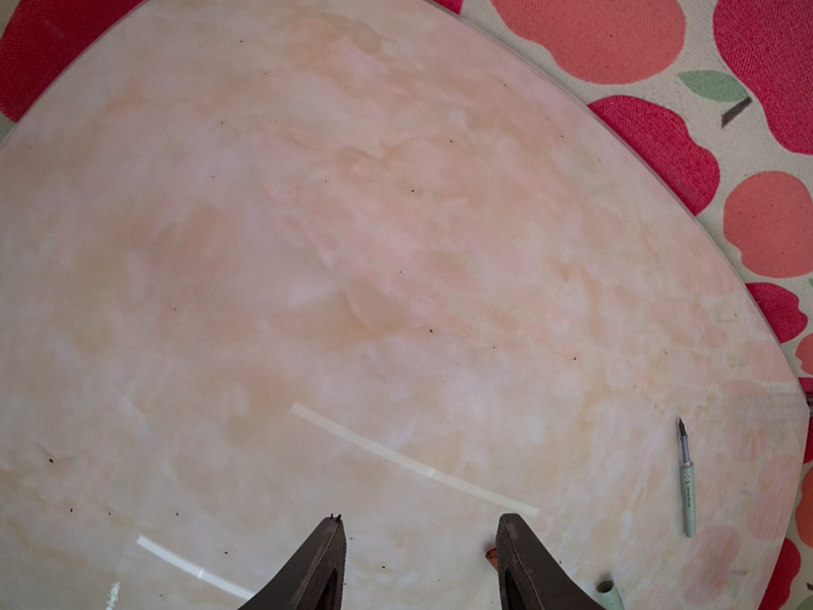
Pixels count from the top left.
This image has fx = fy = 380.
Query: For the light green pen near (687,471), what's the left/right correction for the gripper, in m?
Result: right by 0.226
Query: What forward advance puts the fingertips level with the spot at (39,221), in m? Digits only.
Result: 0.071
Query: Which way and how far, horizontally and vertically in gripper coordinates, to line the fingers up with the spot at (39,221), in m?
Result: left by 0.206, up by 0.085
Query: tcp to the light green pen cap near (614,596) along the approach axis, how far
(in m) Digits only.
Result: 0.049
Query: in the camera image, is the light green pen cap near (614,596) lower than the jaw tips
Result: yes
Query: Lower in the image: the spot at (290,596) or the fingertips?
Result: the spot at (290,596)
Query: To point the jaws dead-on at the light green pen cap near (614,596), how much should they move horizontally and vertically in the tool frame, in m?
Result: right by 0.144, down by 0.173
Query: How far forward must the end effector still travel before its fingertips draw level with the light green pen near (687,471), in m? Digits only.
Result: 0.119
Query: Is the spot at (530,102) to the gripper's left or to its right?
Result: right
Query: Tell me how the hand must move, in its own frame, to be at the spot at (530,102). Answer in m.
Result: right by 0.085, up by 0.150, forward by 0.230
